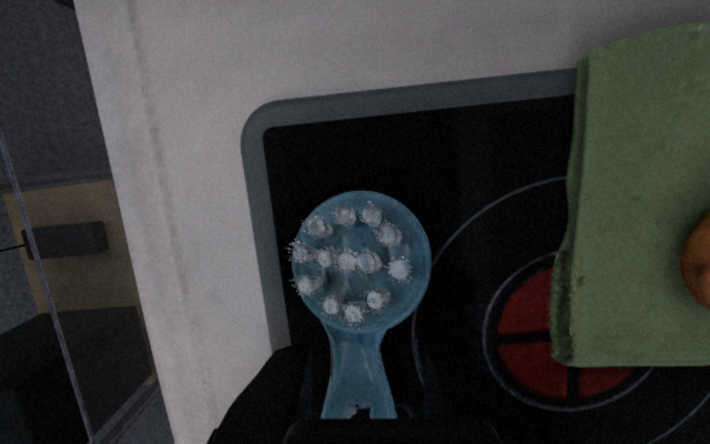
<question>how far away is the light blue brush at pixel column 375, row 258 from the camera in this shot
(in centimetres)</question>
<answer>9 cm</answer>
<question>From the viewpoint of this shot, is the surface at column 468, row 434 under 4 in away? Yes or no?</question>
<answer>Yes</answer>
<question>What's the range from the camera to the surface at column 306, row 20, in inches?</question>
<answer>4 in</answer>
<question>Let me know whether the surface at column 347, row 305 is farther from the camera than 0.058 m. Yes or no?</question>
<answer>Yes</answer>
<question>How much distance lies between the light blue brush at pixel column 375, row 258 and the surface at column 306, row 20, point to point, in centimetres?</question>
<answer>7 cm</answer>
